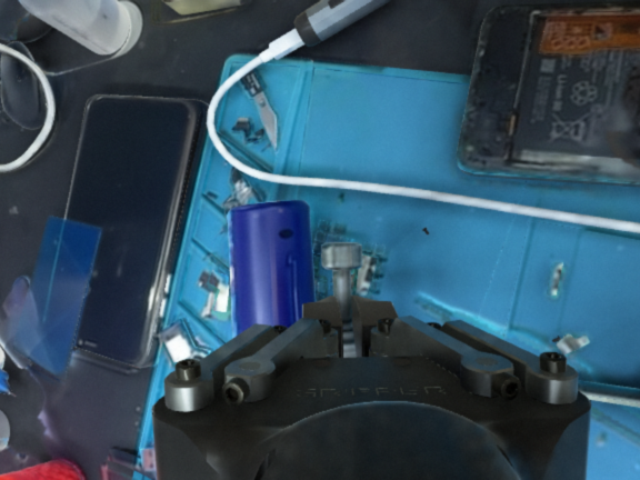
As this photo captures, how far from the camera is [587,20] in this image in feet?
0.783

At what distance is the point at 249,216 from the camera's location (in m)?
0.257

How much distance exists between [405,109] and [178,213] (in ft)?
0.433

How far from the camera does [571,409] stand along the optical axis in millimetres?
115

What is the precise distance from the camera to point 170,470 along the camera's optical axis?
0.374ft

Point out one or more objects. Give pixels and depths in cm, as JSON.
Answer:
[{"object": "small electronic component", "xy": [222, 299], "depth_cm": 29.7}, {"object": "blue film sheet", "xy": [70, 261], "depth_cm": 32.6}, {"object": "black phone", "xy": [123, 147], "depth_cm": 32.2}]

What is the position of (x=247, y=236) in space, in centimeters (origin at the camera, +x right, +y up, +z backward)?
(-3.3, 0.2, -25.7)

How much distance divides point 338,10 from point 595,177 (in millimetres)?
141

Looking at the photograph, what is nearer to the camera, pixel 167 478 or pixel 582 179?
pixel 167 478

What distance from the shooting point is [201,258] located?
1.014 feet

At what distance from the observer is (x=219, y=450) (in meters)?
0.106

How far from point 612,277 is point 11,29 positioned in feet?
1.196

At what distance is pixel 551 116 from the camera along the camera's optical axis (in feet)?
0.791

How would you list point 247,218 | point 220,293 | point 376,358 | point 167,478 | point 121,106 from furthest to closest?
point 121,106 → point 220,293 → point 247,218 → point 376,358 → point 167,478

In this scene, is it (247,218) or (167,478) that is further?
(247,218)

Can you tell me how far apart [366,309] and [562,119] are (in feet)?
0.410

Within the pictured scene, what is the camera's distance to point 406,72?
27.3 centimetres

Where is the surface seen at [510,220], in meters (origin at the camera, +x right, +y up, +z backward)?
(0.085, 0.009, -0.252)
